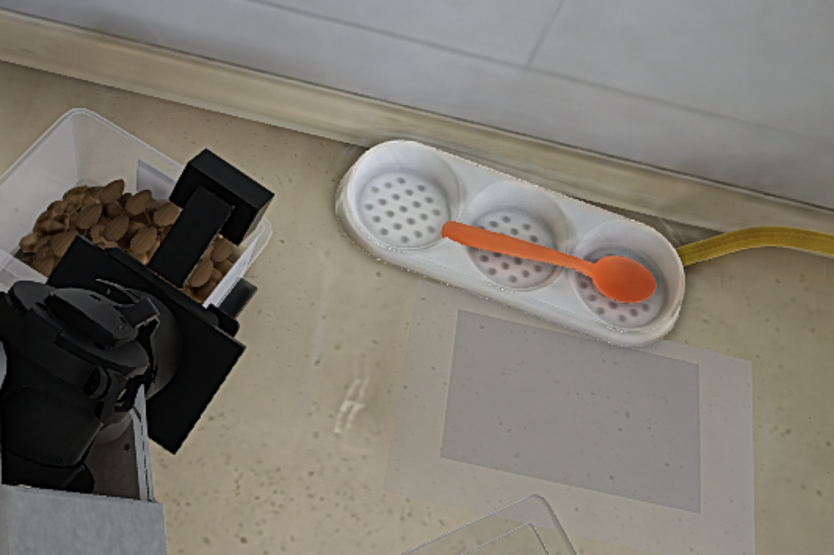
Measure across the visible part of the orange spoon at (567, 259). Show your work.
Real size ~ 14.6 cm
Opposite edges: (479, 227), (654, 291)
Apparent size = sqrt((654 - 479)**2 + (291 - 227)**2) = 186 px
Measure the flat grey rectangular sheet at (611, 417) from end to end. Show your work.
Real size ~ 18.9 cm
Opposite edges: (450, 383), (700, 437)
Apparent size = sqrt((700 - 450)**2 + (437 - 383)**2) = 256 px
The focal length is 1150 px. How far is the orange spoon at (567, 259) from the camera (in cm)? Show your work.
Distance from the camera = focal length * real size / apparent size = 1150 * 14.6 / 186 = 90.3 cm
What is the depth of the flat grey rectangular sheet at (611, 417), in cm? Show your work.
Distance from the camera = focal length * real size / apparent size = 1150 * 18.9 / 256 = 84.9 cm
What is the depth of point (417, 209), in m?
0.905
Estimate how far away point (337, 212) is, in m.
0.889
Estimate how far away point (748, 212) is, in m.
0.941
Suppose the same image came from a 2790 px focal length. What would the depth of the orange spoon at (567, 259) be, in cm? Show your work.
Distance from the camera = focal length * real size / apparent size = 2790 * 14.6 / 186 = 219.0 cm
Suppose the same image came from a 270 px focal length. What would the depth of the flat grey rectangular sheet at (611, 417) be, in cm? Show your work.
Distance from the camera = focal length * real size / apparent size = 270 * 18.9 / 256 = 19.9 cm
